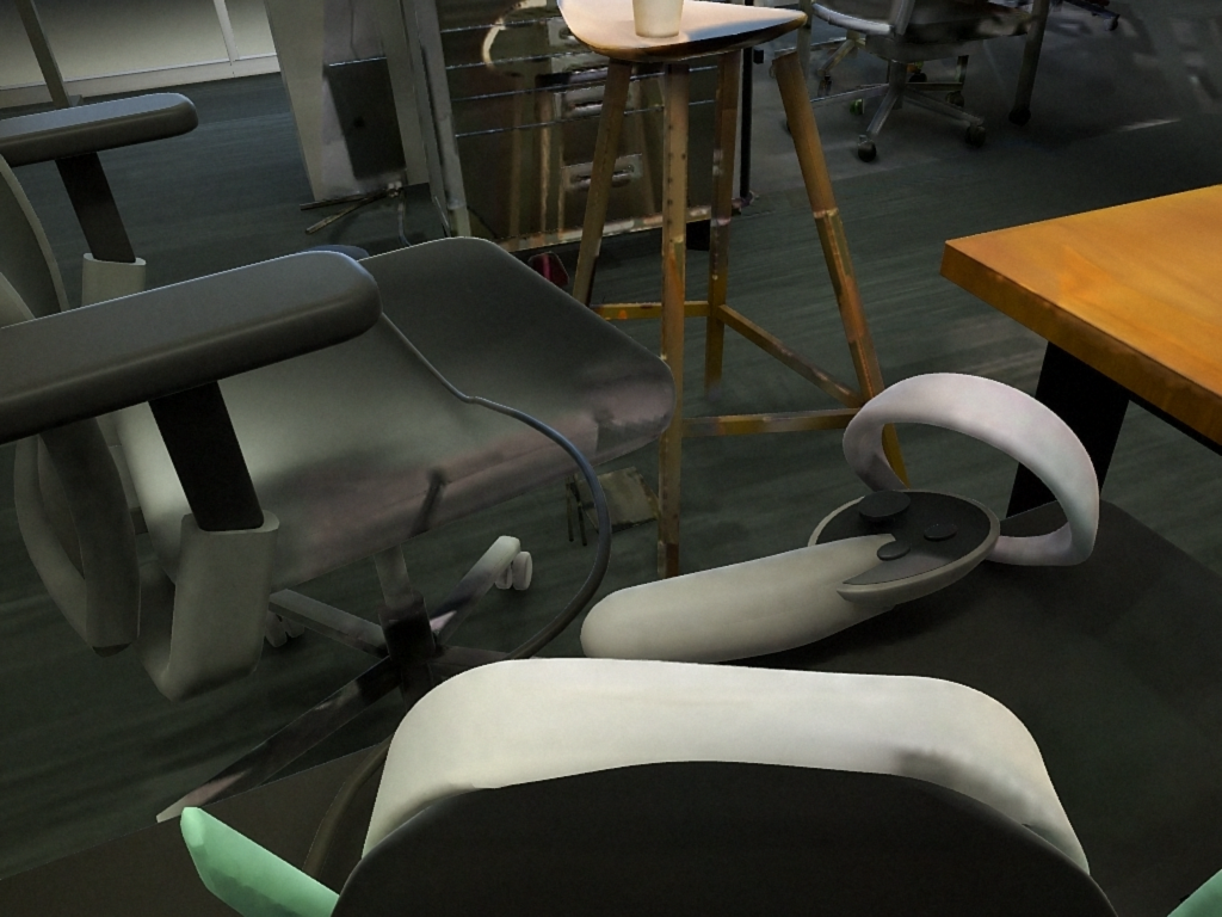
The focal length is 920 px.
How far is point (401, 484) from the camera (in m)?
0.73
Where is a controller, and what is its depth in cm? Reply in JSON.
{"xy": [796, 594], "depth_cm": 32.0}
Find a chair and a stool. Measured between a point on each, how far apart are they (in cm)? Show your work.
Chair: pixel (143, 428), depth ≈ 81.4 cm
Stool: pixel (618, 36), depth ≈ 129.9 cm
Gap across the image ≈ 70.6 cm
Depth gap = 129.9 − 81.4 = 48.5 cm
Straight-line distance = √(gap across the image² + depth gap²) = √(70.6² + 48.5²) = 85.7 cm
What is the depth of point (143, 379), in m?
0.49
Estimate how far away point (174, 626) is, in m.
0.62
